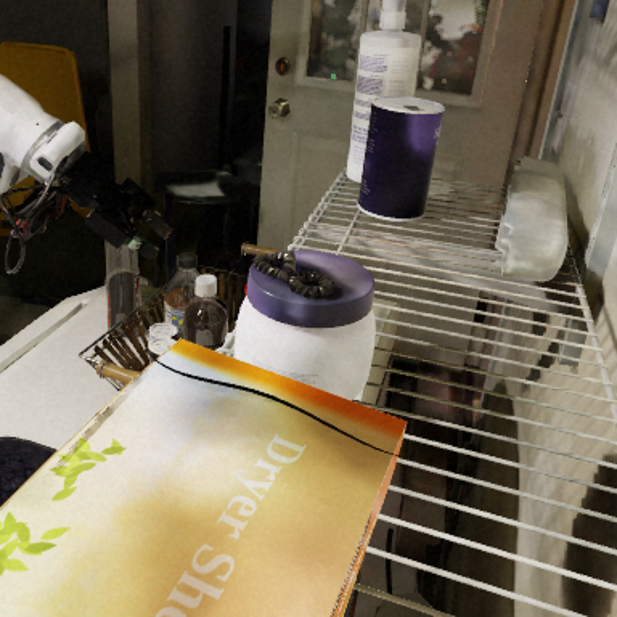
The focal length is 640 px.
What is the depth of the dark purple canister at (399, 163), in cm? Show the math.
Actual size ≈ 15.8 cm
Endpoints: (391, 221), (409, 96)
Size in pixels = √((409 − 391)² + (221 − 96)²) = 126 px
Distance from the camera = focal length × actual size / size in pixels = 640 × 15.8 / 126 = 80.3 cm
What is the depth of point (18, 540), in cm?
18.6
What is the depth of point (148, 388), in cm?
25.5
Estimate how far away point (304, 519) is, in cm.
20.3
